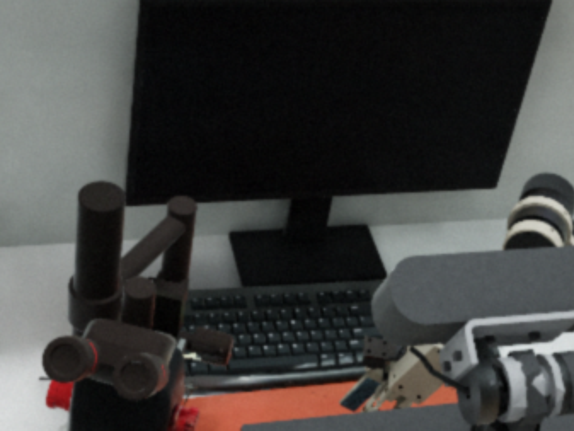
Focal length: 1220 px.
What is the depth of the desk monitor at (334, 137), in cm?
167.8
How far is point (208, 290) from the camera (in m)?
1.628
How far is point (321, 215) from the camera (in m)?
1.728
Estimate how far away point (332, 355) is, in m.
1.573
